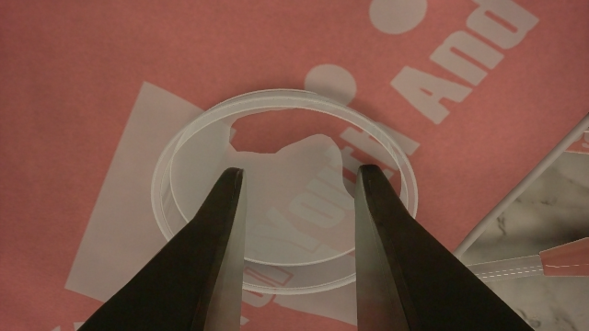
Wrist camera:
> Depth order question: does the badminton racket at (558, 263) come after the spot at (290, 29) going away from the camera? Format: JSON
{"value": true}
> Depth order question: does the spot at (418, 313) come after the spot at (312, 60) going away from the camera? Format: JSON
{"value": false}
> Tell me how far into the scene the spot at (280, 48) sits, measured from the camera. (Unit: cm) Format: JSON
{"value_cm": 14.3}
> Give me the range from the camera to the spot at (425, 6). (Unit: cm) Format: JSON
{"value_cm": 13.3}
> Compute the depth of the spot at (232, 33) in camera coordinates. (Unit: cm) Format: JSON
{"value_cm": 14.2}
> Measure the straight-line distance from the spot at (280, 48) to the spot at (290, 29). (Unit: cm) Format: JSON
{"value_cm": 0.6}
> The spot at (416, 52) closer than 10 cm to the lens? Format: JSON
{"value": false}
